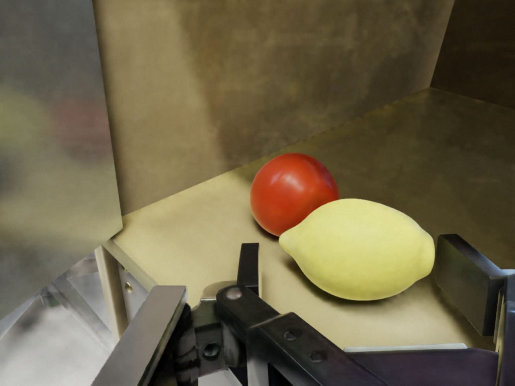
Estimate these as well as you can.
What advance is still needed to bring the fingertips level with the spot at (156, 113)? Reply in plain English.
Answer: That'd be 3.9 cm.
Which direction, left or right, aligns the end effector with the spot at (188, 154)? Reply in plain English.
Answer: Left, I think.
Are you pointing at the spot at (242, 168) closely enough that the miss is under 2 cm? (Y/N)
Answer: N.
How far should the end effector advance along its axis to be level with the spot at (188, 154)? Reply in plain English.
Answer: 5.9 cm in the pointing direction.
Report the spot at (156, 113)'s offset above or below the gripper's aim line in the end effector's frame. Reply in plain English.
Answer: The gripper should go 5.2 cm up.
